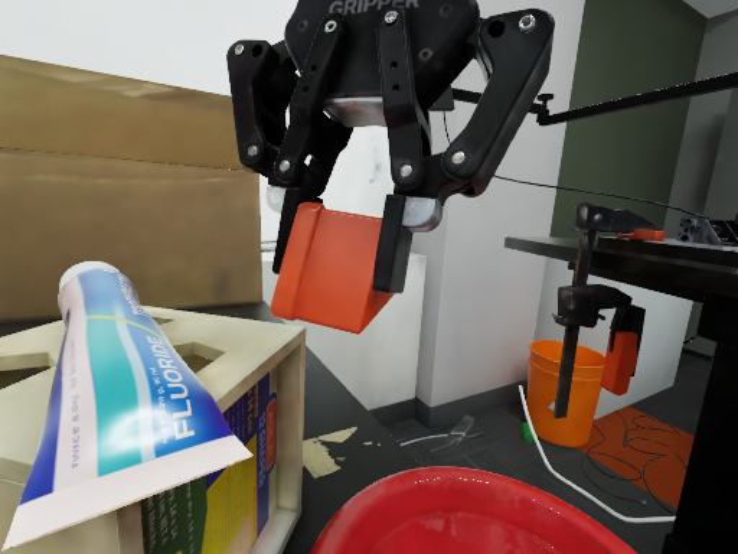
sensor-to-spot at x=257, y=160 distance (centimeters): 15.6
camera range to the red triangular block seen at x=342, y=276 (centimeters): 14.0
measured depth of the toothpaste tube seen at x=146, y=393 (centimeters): 11.0
